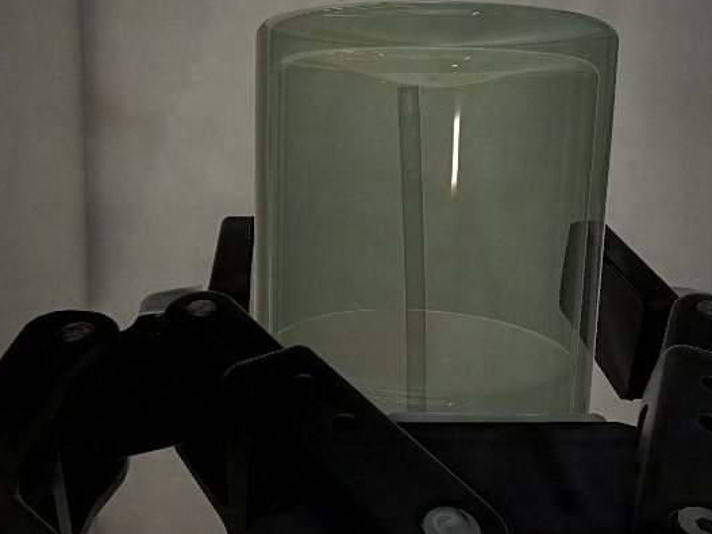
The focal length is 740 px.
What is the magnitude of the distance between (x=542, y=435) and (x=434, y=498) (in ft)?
0.09

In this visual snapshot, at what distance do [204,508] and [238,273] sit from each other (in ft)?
0.64

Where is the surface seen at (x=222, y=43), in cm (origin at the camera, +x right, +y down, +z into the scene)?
(-4.9, -8.1, 26.3)

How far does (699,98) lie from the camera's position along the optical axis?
281 mm

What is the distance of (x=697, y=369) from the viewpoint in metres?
0.10

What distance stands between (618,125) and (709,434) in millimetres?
213

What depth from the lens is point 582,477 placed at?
90 millimetres

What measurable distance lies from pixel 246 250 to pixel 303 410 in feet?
0.19

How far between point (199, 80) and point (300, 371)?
193mm

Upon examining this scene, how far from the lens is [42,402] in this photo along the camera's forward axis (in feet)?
0.31

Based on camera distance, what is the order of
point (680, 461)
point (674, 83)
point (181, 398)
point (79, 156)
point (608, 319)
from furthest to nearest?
point (674, 83) > point (79, 156) > point (608, 319) > point (181, 398) > point (680, 461)

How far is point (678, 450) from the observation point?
8.7 cm

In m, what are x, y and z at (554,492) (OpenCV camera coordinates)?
(0.023, 0.026, 0.088)

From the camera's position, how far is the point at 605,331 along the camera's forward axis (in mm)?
149

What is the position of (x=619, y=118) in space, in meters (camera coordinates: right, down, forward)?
(0.099, -0.056, 0.280)

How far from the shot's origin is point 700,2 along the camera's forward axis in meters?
0.27

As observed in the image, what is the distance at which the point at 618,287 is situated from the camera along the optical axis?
142 mm

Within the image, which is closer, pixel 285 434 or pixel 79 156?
pixel 285 434

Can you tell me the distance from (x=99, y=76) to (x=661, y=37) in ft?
0.68

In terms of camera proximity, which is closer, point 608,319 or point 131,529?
point 608,319

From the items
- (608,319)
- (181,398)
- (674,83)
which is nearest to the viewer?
(181,398)

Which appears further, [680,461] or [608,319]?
[608,319]

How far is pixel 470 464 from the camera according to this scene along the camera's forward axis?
0.300 ft
